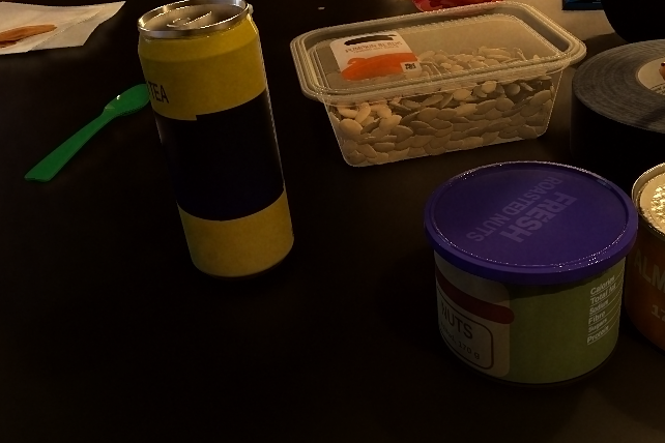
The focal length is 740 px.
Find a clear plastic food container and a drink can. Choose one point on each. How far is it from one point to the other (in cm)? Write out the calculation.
Clear plastic food container: pixel (450, 74), depth ≈ 46.6 cm
Drink can: pixel (211, 134), depth ≈ 35.9 cm
Gap in the image plane ≈ 13.8 cm
Depth gap = 46.6 - 35.9 = 10.7 cm
Straight-line distance = √(gap in the image plane² + depth gap²) = √(13.8² + 10.7²) = 17.5 cm
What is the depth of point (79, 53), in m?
0.803
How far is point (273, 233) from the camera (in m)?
0.400
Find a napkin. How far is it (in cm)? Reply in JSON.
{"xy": [22, 15], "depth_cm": 95.5}
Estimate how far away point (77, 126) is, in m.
0.626
